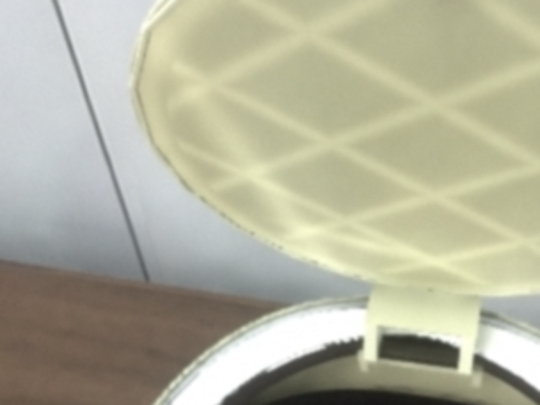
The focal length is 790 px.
> How far back from the lens is the cream colored bin at (x=524, y=79)? Give it in inches.
about 4.2 in
> Which one is closer up, the spot at (x=77, y=15) or the spot at (x=151, y=182)?
the spot at (x=77, y=15)
> Estimate depth: the spot at (x=466, y=285). Give it in inches.
about 6.5 in
> How far off is the spot at (x=539, y=71) from whoever took this picture? Give it in inches.
about 4.1 in
> Which object, the spot at (x=206, y=43) or the spot at (x=489, y=308), has more distance to the camera?
the spot at (x=489, y=308)
> Camera-to-spot at (x=539, y=105) range? Give it in inches.
about 4.3 in
> What distance is there between the cream colored bin at (x=524, y=79) and the spot at (x=206, y=43)? Give it in inches.
about 1.8 in
